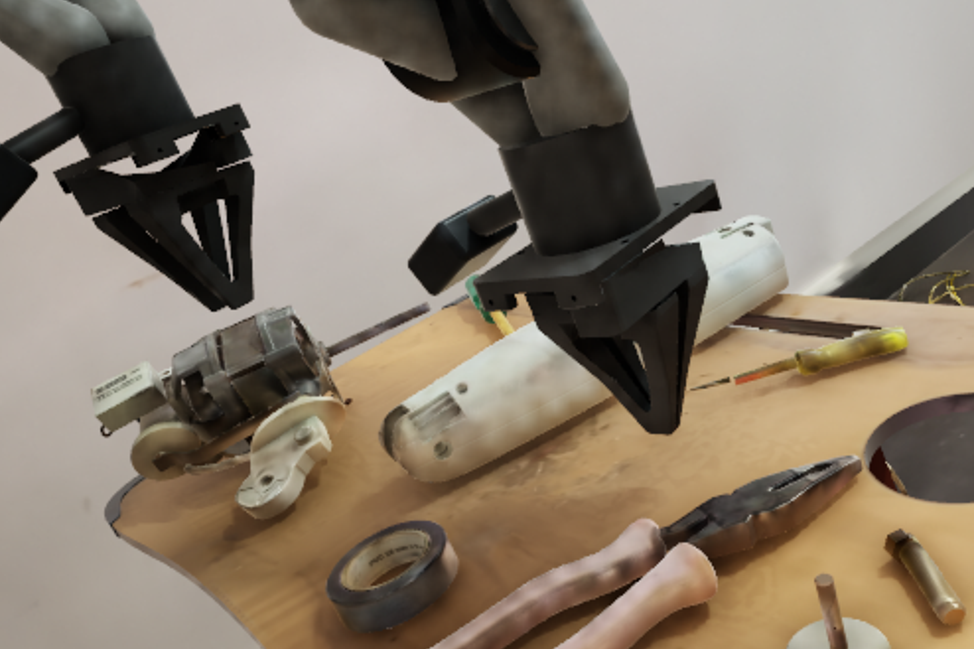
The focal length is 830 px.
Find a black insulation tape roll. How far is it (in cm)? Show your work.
Position in the image: (353, 598)
Edges: (333, 605), (452, 546)
Size in the image = √((452 - 333)² + (605 - 546)²) = 133 px
Real size ≈ 5.6 cm
Distance = focal length · real size / size in the image = 830 · 5.6 / 133 = 34.9 cm
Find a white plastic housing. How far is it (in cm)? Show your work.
Position in the image: (462, 409)
Edges: (465, 363), (513, 449)
Size in the image = √((513 - 465)² + (449 - 363)²) = 98 px
Real size ≈ 5.7 cm
Distance = focal length · real size / size in the image = 830 · 5.7 / 98 = 48.3 cm
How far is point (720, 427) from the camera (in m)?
0.425
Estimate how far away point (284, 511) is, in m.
0.498
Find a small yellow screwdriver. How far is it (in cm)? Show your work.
Position in the image: (882, 344)
Edges: (733, 380), (904, 333)
Size in the image = √((904 - 733)² + (380 - 333)²) = 177 px
Real size ≈ 9.1 cm
Distance = focal length · real size / size in the image = 830 · 9.1 / 177 = 42.7 cm
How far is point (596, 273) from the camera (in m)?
0.303
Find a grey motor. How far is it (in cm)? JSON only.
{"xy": [255, 393], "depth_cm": 55.5}
